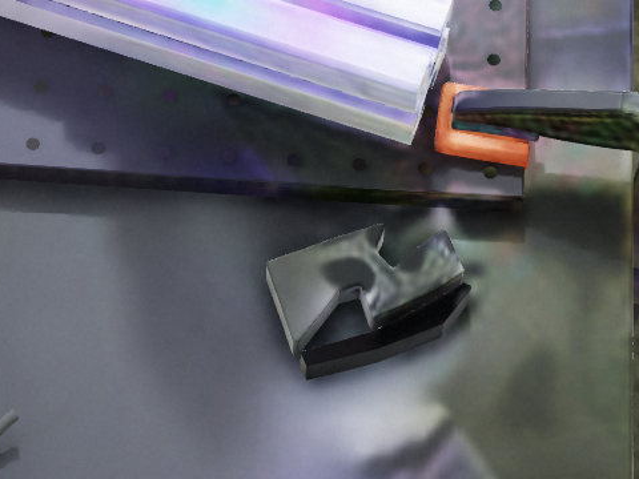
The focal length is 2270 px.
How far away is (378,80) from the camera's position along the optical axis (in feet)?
2.750

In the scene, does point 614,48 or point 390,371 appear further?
point 614,48

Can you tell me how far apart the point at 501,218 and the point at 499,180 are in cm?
1.6

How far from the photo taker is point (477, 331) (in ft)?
2.787

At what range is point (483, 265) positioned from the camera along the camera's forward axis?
2.826 feet

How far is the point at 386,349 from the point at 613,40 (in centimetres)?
16.8

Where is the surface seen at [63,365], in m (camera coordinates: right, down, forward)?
(-0.095, 0.047, 0.842)

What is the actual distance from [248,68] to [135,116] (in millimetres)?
48

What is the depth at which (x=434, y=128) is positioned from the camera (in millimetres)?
873

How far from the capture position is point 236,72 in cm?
86.6

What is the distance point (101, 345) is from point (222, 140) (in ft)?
0.303

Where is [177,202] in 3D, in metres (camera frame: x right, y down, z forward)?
(-0.054, -0.014, 0.872)

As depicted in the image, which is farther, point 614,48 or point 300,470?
point 614,48

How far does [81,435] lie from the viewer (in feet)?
2.722

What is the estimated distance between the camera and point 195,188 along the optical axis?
87.0 centimetres

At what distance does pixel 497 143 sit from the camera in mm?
862

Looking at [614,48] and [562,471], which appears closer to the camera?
[562,471]
